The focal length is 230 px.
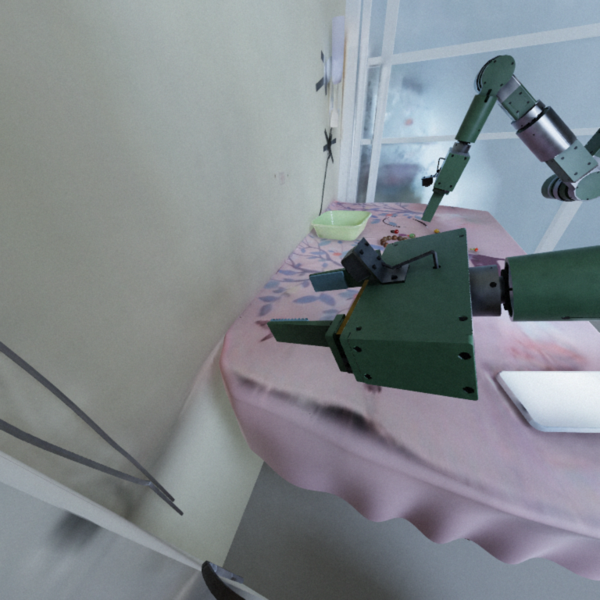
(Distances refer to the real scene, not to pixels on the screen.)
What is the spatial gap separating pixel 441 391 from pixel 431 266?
0.303ft

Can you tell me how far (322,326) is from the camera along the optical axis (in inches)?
7.39

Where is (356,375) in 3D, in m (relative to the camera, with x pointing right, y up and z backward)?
(0.040, -0.053, -0.164)

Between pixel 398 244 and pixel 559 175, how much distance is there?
0.618 m

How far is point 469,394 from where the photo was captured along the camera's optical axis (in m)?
0.127

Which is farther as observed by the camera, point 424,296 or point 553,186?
point 553,186

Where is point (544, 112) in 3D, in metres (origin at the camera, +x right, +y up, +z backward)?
(0.510, 0.391, -0.487)

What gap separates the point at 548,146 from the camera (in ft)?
1.632

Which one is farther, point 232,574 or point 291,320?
point 232,574

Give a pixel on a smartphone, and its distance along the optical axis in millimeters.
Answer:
(558,404), 284 millimeters

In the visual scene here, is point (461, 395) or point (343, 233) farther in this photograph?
point (343, 233)

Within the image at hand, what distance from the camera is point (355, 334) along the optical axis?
0.482ft

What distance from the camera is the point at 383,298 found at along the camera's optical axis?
0.170 metres

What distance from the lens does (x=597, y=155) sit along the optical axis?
1.697ft

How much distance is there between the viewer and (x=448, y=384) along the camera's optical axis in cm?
13.0

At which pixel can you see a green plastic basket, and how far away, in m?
(326, 223), 0.876 m

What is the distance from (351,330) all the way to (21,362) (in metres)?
0.233

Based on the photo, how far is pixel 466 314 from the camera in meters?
0.125

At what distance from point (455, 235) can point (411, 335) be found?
135mm
